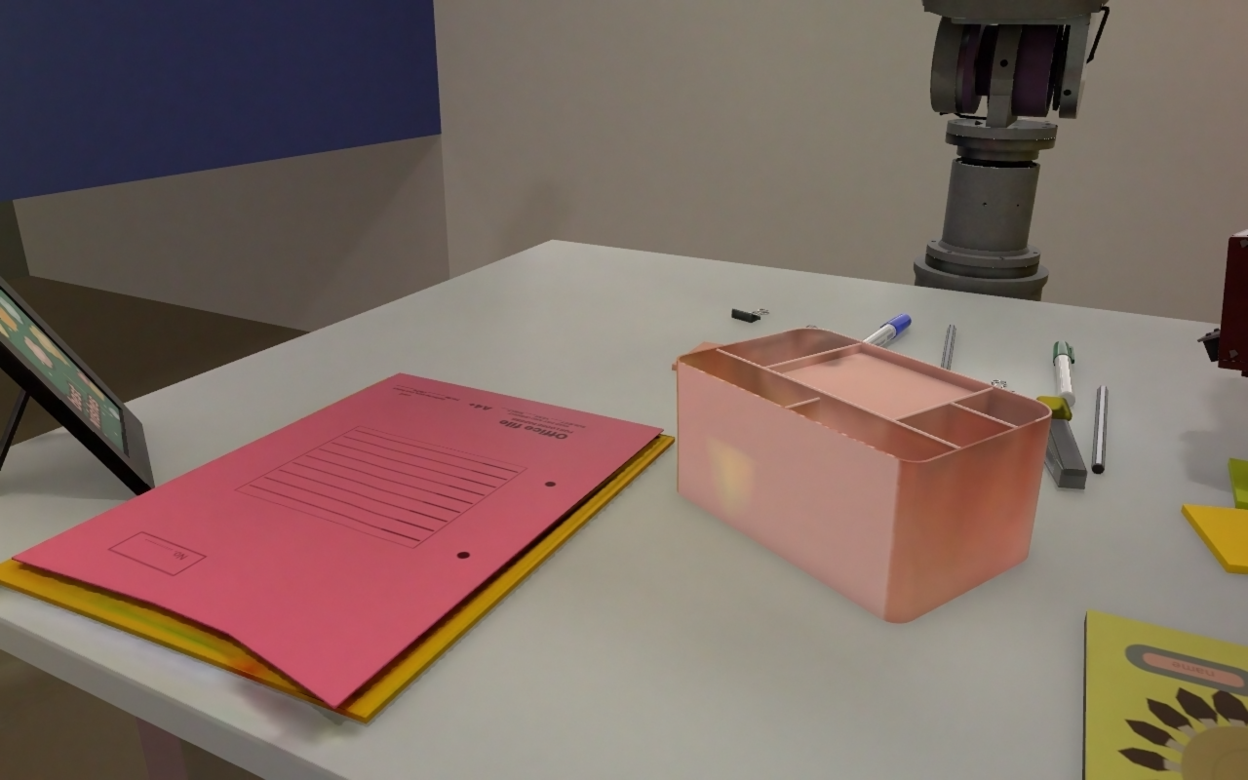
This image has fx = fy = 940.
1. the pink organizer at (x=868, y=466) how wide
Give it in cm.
22.3
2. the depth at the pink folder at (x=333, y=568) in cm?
52.1
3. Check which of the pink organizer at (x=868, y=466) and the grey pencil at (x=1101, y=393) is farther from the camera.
grey pencil
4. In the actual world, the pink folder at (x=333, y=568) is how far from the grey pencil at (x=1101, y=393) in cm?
63.6
